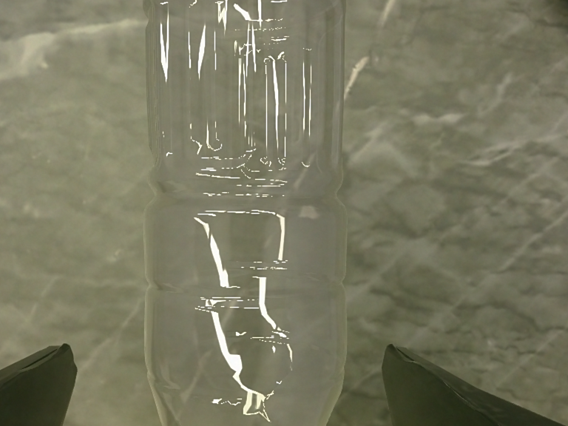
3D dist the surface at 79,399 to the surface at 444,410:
148 mm
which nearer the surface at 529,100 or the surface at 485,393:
the surface at 485,393
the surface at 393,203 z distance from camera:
199 mm
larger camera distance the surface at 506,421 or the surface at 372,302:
the surface at 372,302
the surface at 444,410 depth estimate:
105 mm
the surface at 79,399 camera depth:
196 mm
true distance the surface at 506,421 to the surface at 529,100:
148 mm
